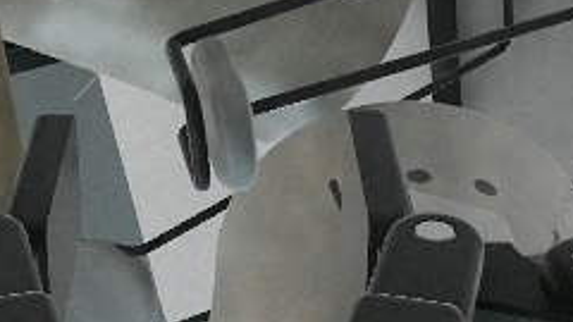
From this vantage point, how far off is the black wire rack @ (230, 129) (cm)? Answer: I'd say 22.5 cm.
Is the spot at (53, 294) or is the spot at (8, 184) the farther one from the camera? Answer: The spot at (8, 184), I'd say.
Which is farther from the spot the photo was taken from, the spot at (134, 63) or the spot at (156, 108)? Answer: The spot at (156, 108) is the farther one.
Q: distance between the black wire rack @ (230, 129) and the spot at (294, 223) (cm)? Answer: I'd say 5.7 cm.
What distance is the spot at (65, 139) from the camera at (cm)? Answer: It's 19.7 cm away.
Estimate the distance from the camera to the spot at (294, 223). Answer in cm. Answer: The spot at (294, 223) sits about 27.8 cm away.
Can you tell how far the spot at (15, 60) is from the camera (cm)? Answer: The spot at (15, 60) sits about 180.4 cm away.
